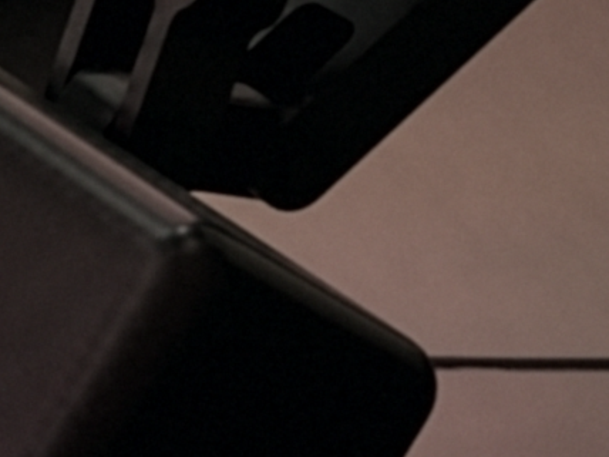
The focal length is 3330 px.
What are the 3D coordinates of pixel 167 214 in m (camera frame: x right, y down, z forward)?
(-0.013, -0.001, 0.328)

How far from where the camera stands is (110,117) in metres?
0.419

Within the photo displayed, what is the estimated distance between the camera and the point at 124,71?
0.428 meters

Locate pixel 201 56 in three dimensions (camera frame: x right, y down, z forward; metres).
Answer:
(-0.013, -0.021, 0.416)

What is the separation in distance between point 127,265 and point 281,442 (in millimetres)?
24

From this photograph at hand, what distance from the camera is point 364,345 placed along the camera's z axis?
1.099 ft

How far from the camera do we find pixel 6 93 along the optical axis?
1.188 feet

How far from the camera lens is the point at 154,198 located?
0.332 metres

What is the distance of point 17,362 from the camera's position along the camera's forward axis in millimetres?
332

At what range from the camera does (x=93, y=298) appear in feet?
1.074

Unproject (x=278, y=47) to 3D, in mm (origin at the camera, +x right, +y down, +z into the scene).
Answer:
(-3, -24, 444)

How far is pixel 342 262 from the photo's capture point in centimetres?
192.1

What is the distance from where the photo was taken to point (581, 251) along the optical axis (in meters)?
1.932

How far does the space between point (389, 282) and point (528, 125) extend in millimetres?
329
